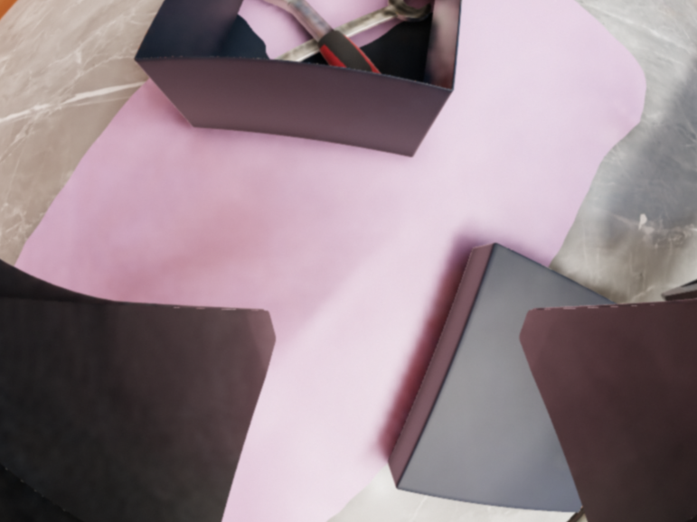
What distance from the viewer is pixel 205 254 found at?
0.586 feet

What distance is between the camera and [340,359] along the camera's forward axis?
17.7 centimetres

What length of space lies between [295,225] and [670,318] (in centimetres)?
16.4

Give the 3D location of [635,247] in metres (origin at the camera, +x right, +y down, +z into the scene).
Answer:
(0.195, -0.012, 0.189)

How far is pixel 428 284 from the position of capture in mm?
181

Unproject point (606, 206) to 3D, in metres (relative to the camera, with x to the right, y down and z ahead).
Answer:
(0.167, -0.038, 0.190)

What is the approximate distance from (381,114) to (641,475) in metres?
0.147

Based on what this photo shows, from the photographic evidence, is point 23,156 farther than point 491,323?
Yes

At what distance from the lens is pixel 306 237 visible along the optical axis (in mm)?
181

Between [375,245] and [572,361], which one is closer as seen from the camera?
[572,361]

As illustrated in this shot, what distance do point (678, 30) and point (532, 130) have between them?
29.7cm

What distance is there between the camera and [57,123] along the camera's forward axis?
0.184 meters

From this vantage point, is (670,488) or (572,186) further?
(572,186)

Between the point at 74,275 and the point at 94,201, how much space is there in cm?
4.6

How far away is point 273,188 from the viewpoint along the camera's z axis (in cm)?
18.1

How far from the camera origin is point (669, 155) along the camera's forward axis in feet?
0.642

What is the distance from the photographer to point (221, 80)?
128 mm
